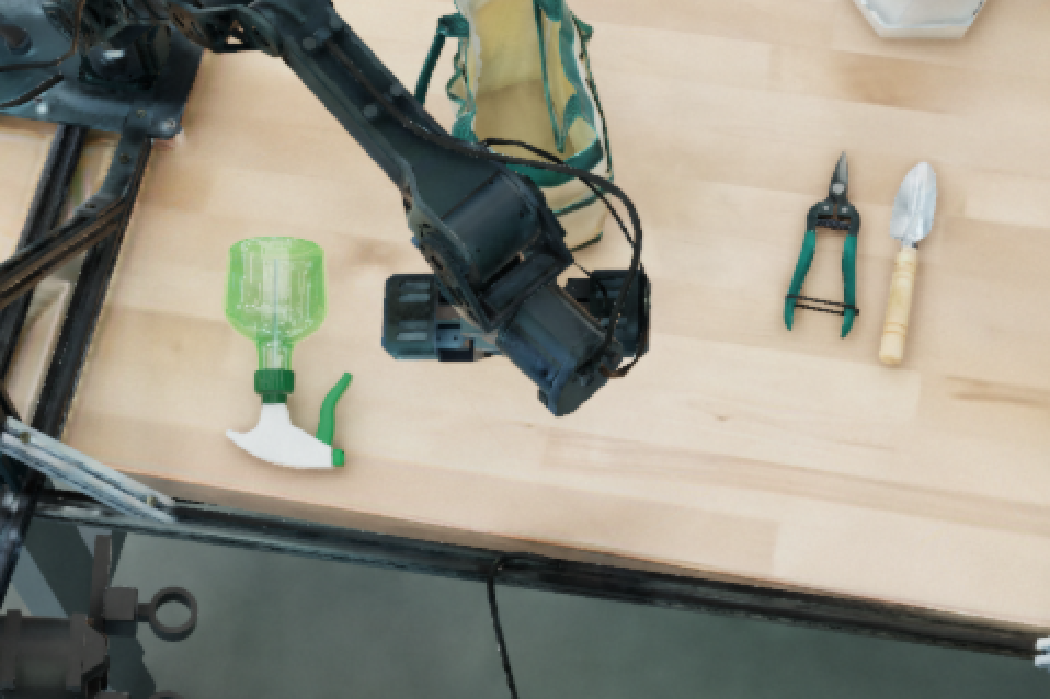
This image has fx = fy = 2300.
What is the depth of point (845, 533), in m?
1.675
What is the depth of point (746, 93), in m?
1.865
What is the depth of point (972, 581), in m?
1.650
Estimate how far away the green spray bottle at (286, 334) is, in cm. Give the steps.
Real size ≈ 17.3 cm
Edge pixels: (283, 236), (291, 466)
Apparent size = √((291 - 283)² + (466 - 236)²) = 230 px
Depth = focal length × real size / apparent size = 2300 × 17.3 / 230 = 173.0 cm
